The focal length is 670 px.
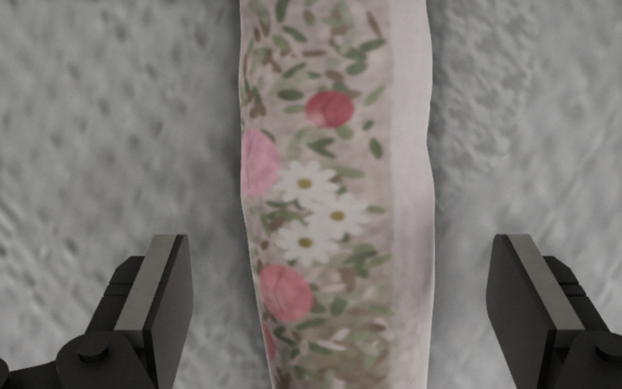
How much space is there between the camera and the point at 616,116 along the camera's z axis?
169mm

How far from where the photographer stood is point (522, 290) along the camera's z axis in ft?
0.437

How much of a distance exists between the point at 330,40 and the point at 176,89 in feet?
0.144

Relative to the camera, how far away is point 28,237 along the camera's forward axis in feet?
0.580

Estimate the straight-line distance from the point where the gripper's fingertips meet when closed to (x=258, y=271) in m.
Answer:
0.019

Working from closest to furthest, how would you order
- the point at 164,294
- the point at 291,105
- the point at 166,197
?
the point at 164,294, the point at 291,105, the point at 166,197

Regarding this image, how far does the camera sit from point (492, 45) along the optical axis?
16.5 cm

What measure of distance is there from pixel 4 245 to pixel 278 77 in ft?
0.288

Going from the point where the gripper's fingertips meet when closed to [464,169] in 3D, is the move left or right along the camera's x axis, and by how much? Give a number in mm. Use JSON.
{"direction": "right", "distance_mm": 32}

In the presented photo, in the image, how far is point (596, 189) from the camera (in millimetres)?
174

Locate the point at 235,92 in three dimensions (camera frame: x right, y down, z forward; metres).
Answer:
(-0.019, -0.025, 0.168)

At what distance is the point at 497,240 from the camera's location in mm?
151

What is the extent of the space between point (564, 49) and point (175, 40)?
0.313 feet

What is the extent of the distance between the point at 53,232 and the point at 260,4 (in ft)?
0.269

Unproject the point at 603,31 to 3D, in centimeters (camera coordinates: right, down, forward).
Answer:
(7.1, -4.0, 16.4)

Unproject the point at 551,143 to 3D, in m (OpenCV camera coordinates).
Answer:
(0.061, -0.013, 0.171)

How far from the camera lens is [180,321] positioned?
14.5cm

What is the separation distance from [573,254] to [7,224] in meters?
0.149

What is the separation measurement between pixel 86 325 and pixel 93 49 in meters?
0.073

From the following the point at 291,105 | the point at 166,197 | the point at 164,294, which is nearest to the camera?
the point at 164,294

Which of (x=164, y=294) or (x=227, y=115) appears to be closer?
(x=164, y=294)

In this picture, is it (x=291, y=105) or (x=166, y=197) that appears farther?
(x=166, y=197)

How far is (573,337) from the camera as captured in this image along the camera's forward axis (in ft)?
0.393

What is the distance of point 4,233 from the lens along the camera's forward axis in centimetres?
17.7

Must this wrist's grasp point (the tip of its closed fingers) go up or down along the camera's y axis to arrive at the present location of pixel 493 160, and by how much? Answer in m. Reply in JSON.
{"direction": "up", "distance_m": 0.025}

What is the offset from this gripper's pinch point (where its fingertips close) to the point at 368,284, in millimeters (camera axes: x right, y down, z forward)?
(6, 3, -7)

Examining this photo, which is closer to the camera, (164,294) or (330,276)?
(164,294)
